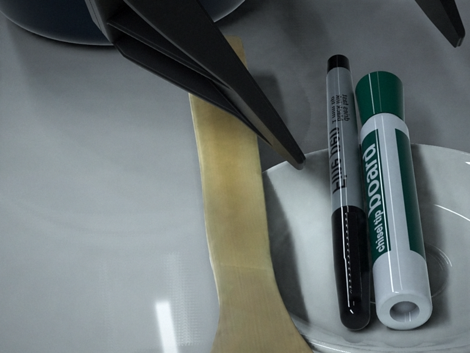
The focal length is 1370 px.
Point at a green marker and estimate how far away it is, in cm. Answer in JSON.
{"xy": [379, 159], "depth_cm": 46.9}
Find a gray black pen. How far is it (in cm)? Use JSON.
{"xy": [341, 127], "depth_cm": 49.1}
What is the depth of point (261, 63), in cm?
59.9
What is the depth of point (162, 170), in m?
0.53
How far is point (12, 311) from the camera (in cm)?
45.9
